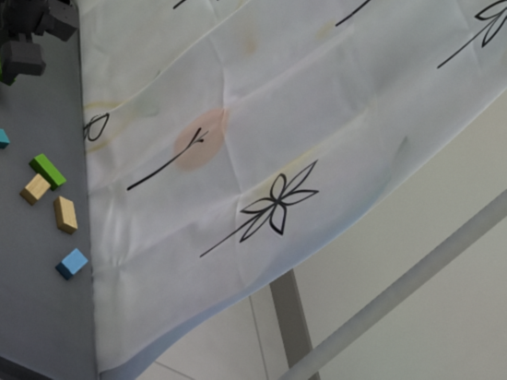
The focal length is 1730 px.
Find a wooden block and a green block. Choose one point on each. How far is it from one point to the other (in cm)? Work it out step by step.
Wooden block: at (63, 213), depth ~ 250.3 cm
Green block: at (42, 168), depth ~ 254.8 cm
Gap in the image plane ~ 7.3 cm
Depth gap = 254.8 - 250.3 = 4.5 cm
Total distance = sqrt(gap in the image plane**2 + depth gap**2) = sqrt(7.3**2 + 4.5**2) = 8.6 cm
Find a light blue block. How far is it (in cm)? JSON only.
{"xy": [72, 258], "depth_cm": 244.4}
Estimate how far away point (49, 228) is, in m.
2.485
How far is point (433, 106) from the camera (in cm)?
215.2
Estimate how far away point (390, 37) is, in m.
2.304
